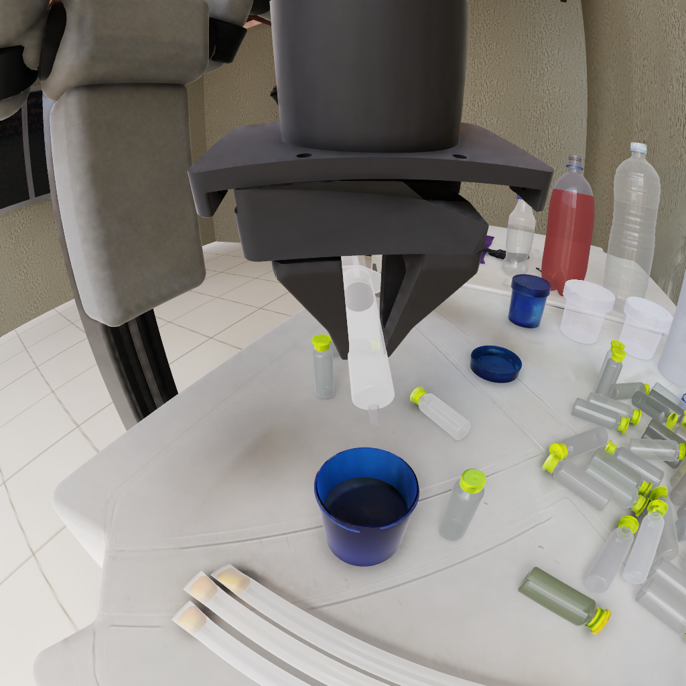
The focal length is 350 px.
| the spot at (116, 265) range from camera | 319 mm. |
| lens-to-vial @ (648, 591) distance | 116 mm. |
| farther one between the spot at (123, 63) and the big clear water bottle @ (630, 206) | The big clear water bottle @ (630, 206). |
| distance camera to the spot at (141, 469) | 247 mm. |
| lens-to-spot at (293, 111) distance | 78 mm. |
